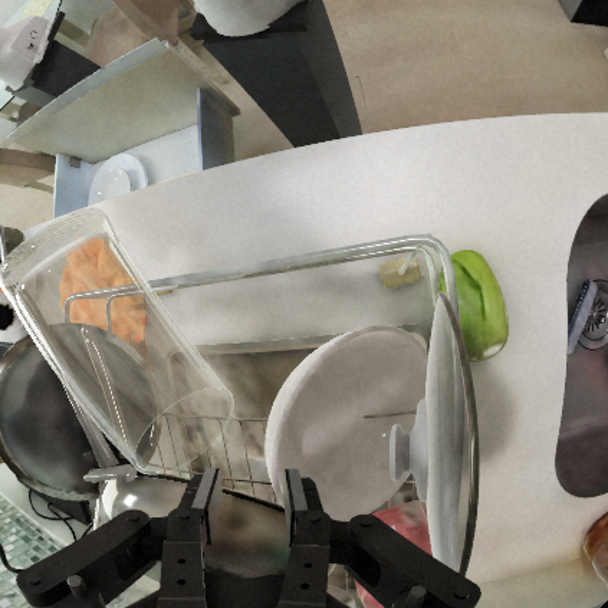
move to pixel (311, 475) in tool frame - Right 1.7 in / down 2.1 in / forward 3.7 in
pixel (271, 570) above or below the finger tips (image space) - Below
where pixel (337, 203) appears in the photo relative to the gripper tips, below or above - Above
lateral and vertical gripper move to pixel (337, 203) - Right 3.1 in / up 7.1 in
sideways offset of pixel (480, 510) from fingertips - Right 9.9 in
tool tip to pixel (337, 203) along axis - 7.3 in
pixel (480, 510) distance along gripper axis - 5.0 in
